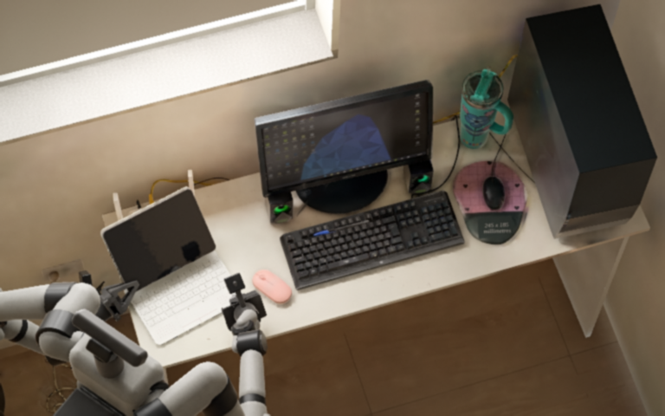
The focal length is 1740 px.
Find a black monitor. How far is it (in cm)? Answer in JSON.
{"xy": [346, 139], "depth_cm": 435.7}
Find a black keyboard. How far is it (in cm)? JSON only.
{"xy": [329, 256], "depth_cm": 442.8}
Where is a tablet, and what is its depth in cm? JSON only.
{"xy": [167, 245], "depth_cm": 436.5}
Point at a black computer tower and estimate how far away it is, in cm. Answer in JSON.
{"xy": [603, 128], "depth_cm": 417.5}
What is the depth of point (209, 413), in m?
3.79
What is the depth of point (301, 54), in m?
4.28
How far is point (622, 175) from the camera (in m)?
4.18
